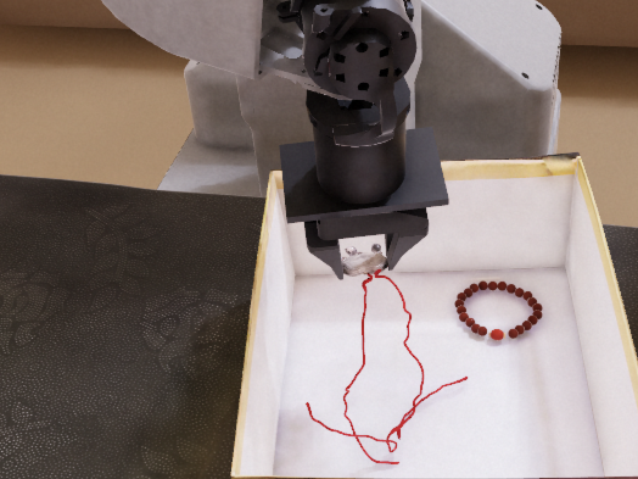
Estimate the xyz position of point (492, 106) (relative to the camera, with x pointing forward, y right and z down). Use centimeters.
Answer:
(130.4, 21.3, -16.3)

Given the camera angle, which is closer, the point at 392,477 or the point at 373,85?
the point at 373,85

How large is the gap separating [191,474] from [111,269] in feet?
0.836

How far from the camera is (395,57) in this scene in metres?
0.572

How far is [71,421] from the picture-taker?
31.17 inches

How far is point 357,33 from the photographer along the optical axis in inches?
21.74

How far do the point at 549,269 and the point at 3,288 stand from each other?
0.480m

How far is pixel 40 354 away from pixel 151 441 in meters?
0.145

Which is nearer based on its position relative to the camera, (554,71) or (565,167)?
(565,167)

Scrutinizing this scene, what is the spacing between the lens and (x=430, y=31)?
1291mm

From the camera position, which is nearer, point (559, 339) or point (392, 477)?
point (392, 477)

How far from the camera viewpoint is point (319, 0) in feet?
1.855

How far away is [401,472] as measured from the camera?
730 mm

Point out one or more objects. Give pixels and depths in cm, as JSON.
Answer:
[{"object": "red bead bracelet", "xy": [535, 316], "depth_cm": 83.0}]

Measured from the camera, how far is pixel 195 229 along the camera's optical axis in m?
0.970

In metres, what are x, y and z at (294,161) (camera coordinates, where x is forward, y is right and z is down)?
(0.686, -0.017, -0.051)

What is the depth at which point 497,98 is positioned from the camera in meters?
1.295

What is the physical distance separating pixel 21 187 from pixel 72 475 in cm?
39.4
